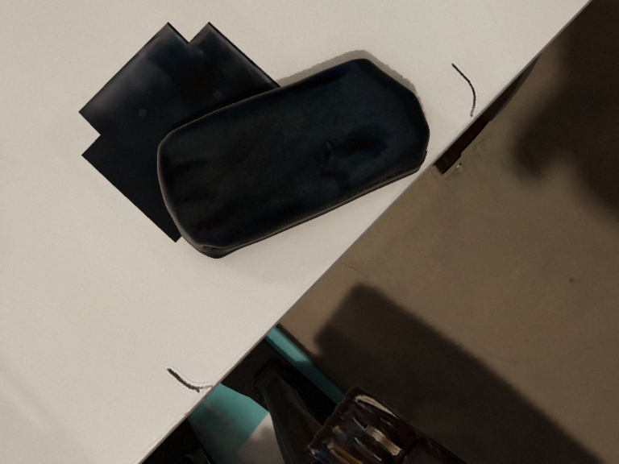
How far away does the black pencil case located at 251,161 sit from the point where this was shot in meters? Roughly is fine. ~0.8 m
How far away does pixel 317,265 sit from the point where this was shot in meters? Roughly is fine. ~0.8 m
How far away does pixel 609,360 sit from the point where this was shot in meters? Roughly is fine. ~1.6 m
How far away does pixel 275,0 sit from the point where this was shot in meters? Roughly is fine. ~0.9 m
